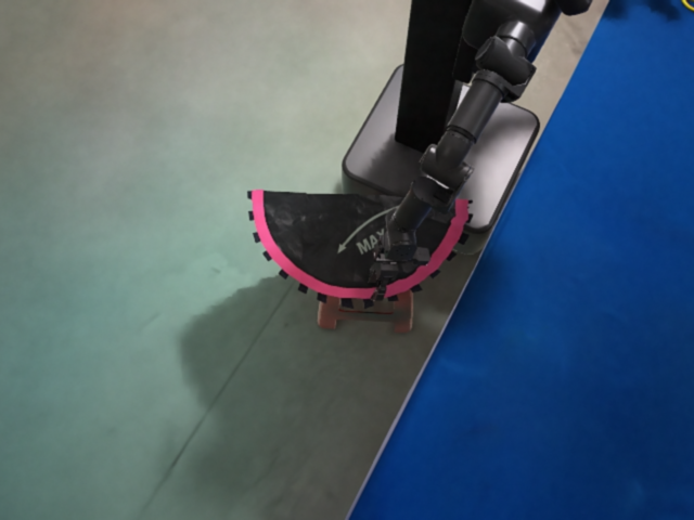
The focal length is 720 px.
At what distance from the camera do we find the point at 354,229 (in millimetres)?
2428

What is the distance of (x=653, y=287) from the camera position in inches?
84.85

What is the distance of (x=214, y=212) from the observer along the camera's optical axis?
301.9 centimetres

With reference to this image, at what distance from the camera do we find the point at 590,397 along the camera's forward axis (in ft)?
6.689

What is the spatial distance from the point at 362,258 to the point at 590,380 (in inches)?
31.16

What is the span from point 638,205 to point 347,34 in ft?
5.455

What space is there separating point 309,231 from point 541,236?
2.472ft

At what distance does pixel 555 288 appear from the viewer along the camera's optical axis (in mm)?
2152

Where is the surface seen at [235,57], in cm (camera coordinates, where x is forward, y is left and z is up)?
(329.8, 51.0, 92.7)

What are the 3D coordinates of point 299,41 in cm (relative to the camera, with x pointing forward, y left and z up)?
(333.1, 21.8, 100.8)

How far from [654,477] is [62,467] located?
2006 mm

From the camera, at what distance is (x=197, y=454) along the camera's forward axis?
2667 millimetres

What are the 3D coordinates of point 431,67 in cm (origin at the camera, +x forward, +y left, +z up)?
(228.3, -26.3, 60.5)

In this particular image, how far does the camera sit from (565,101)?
238.3 centimetres

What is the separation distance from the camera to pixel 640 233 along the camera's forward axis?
2.217 m

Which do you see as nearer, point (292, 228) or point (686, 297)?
point (686, 297)

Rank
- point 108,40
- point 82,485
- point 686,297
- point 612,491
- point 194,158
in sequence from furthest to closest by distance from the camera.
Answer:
point 108,40, point 194,158, point 82,485, point 686,297, point 612,491

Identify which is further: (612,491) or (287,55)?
(287,55)

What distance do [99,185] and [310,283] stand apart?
123.3 cm

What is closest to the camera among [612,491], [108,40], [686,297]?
[612,491]

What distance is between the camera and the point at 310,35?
10.972 feet

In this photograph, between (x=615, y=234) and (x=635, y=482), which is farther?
(x=615, y=234)

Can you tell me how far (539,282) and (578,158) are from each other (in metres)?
0.443
